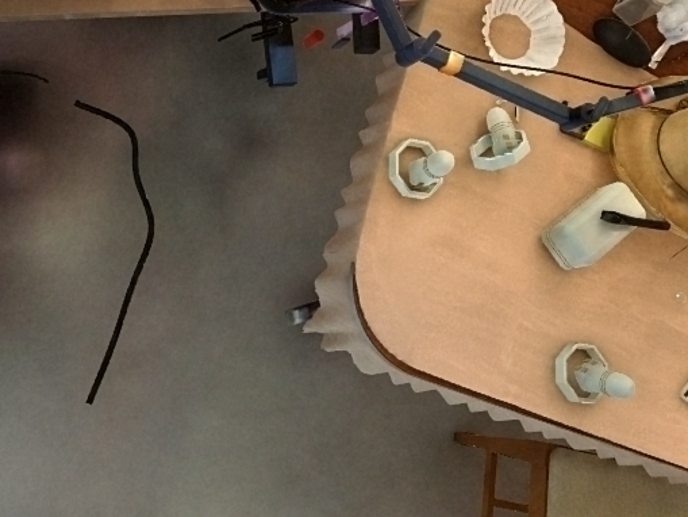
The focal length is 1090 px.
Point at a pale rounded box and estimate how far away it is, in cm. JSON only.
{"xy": [600, 217], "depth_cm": 165.0}
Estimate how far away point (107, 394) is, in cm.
225.1
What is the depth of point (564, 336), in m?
1.701
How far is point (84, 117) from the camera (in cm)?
235.1
